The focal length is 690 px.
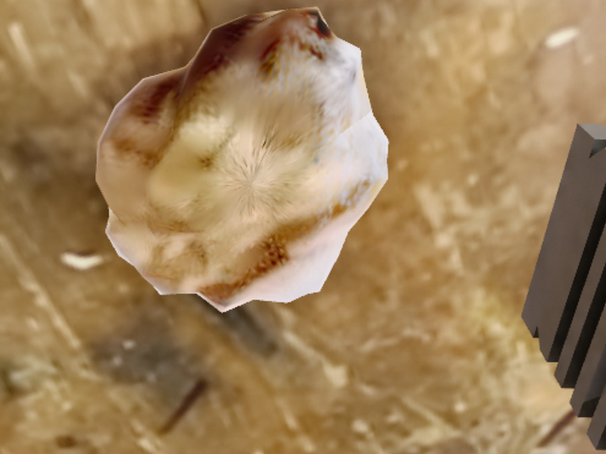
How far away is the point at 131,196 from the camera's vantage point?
0.091 metres

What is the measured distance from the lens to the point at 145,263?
9.8 cm

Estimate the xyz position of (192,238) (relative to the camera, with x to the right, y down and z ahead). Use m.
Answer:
(-0.015, 0.001, 0.094)

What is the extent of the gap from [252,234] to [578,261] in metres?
0.041

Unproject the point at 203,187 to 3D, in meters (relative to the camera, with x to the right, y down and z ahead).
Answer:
(-0.013, -0.005, 0.088)

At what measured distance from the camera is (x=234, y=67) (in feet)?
0.284

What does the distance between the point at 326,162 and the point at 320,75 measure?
11 mm

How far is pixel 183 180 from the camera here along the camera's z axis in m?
0.088

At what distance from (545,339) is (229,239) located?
4.1 cm

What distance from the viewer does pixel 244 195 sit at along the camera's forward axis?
8.9 centimetres

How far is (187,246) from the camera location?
0.095 meters

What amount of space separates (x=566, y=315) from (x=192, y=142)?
0.048 meters

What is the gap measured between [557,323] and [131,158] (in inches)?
2.18

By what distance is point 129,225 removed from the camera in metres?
0.096

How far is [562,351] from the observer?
0.234ft

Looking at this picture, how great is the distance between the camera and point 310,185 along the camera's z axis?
0.090 metres

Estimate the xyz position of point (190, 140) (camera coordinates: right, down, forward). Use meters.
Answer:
(-0.015, -0.011, 0.087)
